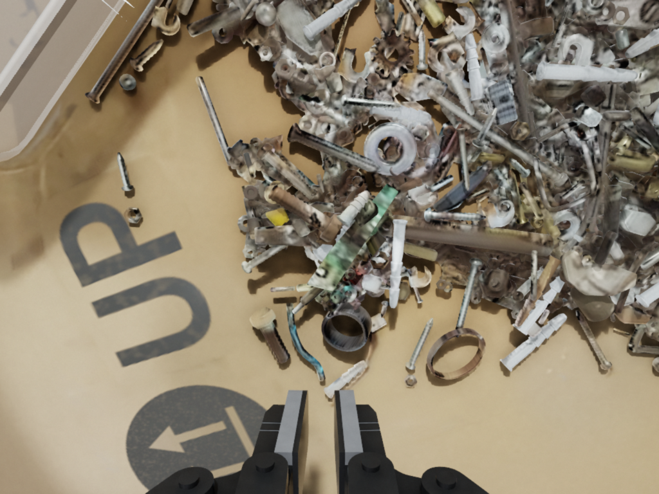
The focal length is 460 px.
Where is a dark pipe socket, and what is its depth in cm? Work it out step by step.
Position in the image: (335, 338)
Edge pixels: (323, 319), (369, 334)
Size in the image = √((369 - 323)² + (334 - 319)²) = 48 px
Actual size ≈ 2.2 cm
Distance = focal length × actual size / size in the image = 460 × 2.2 / 48 = 21.1 cm
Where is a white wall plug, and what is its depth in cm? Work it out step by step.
Position in the image: (397, 253)
Edge pixels: (390, 306), (400, 219)
Size in the image = √((400 - 390)² + (306 - 219)²) = 88 px
Actual size ≈ 4.0 cm
Distance = focal length × actual size / size in the image = 460 × 4.0 / 88 = 20.9 cm
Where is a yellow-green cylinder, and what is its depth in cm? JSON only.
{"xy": [431, 10], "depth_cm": 19.4}
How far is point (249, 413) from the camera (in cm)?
23.8
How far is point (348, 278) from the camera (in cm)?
19.7
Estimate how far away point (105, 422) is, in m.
0.238
